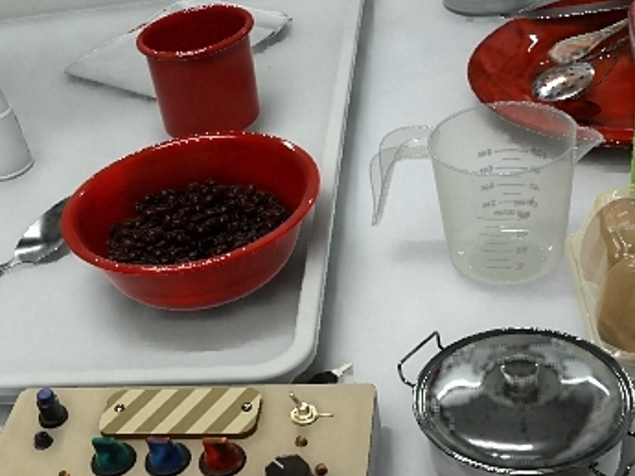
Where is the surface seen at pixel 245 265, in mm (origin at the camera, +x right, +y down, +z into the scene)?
(-41, 16, 587)

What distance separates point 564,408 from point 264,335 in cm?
19.6

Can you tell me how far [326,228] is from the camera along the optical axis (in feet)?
2.088

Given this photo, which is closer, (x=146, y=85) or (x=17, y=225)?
(x=17, y=225)

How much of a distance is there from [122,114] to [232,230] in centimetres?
25.6

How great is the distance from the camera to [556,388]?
47.2 centimetres

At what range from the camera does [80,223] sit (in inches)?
25.06

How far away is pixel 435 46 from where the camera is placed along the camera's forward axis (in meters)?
0.906

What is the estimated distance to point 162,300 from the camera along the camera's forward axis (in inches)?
23.61

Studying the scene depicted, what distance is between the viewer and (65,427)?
0.516m

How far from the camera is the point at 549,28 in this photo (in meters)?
0.862

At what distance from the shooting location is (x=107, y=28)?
104.8 centimetres

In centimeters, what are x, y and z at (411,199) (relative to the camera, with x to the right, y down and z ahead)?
(6.3, -2.6, 70.7)

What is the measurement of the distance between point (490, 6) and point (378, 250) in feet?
1.180

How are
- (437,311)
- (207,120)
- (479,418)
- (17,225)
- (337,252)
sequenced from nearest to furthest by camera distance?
(479,418), (437,311), (337,252), (17,225), (207,120)

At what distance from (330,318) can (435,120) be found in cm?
24.5

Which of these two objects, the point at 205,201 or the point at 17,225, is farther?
the point at 17,225
